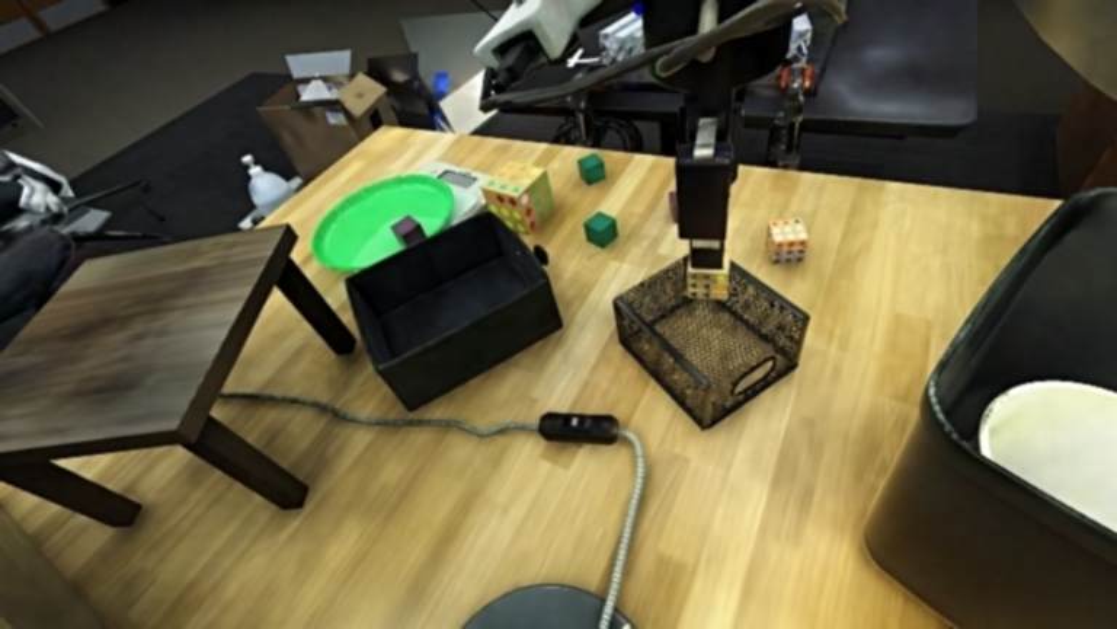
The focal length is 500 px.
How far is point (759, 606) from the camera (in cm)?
30.3
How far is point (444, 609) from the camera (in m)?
0.337
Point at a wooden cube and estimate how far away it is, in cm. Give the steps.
Position in the image: (522, 208)
Endpoints: (499, 171), (546, 218)
Size in the image = √((546 - 499)² + (218 - 171)²) = 66 px
True size ≈ 7.6 cm
Distance = focal length · true size / size in the image = 500 · 7.6 / 66 = 57.6 cm
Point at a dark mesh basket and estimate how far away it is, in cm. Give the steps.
Position in the image: (797, 312)
Endpoints: (658, 271), (768, 387)
Size in the image = √((768 - 658)² + (387 - 271)²) = 160 px
True size ≈ 12.6 cm
Distance = focal length · true size / size in the image = 500 · 12.6 / 160 = 39.4 cm
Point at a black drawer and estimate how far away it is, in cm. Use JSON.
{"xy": [492, 312], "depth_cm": 42.3}
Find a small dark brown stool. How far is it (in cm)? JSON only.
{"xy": [103, 390], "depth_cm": 32.7}
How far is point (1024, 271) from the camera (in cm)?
26.1
